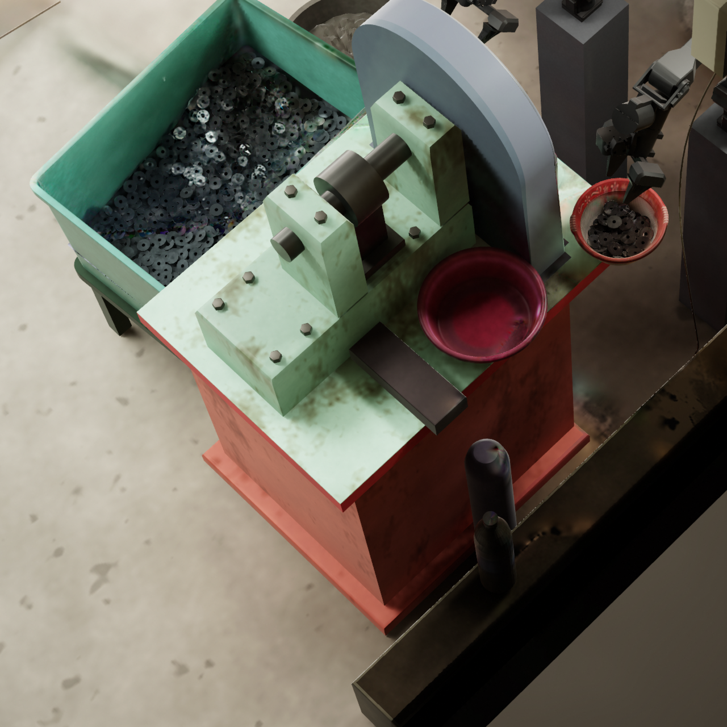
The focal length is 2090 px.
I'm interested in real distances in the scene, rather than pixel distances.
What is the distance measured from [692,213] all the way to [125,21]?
1.74 metres

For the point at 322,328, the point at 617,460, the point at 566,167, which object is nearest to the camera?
the point at 322,328

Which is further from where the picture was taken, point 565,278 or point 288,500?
point 288,500

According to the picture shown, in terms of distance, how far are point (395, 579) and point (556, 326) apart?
0.71 meters

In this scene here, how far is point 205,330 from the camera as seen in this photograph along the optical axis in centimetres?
409.8

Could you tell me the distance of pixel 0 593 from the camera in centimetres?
483.7

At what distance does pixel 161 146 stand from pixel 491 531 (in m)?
1.24

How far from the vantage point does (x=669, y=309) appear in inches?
196.03

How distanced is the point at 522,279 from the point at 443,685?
89.6cm

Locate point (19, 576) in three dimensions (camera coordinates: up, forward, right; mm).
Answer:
(-494, 4851, -797)

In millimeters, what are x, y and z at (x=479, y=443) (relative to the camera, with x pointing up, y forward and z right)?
(-164, 4272, 236)

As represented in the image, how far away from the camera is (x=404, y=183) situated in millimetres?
4057

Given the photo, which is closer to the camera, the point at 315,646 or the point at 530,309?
the point at 530,309

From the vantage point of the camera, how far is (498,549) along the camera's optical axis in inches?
167.51

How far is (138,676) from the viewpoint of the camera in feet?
15.46

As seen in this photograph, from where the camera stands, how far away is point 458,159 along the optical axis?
12.914 ft

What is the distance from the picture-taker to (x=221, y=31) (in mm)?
4733
